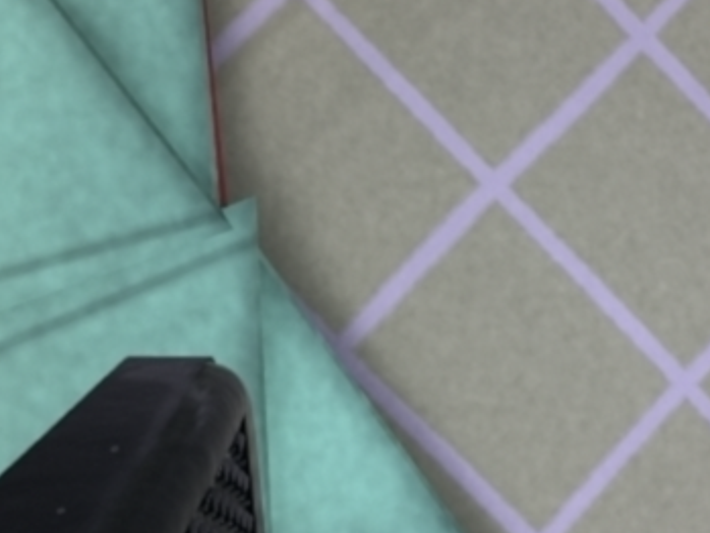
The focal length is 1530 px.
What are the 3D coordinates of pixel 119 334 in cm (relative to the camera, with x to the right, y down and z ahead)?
(-3.5, 1.0, 22.9)

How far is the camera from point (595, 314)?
0.260 metres

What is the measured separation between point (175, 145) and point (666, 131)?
0.086m

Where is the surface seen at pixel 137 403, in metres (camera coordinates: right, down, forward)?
(-0.009, 0.006, 0.068)

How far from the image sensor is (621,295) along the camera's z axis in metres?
0.261

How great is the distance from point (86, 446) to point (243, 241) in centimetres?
17.1

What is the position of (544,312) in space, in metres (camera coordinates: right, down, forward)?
(0.032, 0.008, 0.258)

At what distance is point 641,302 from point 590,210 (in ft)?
0.059

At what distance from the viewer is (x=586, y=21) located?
264mm

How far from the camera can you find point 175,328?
0.231 m

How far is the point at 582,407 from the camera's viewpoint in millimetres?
258

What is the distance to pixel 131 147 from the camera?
0.761 ft

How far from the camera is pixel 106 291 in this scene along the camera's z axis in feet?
0.754

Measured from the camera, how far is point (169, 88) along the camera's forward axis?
238mm

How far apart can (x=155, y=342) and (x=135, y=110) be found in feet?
0.113

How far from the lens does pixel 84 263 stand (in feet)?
0.753

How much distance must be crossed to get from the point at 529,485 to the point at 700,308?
44 mm
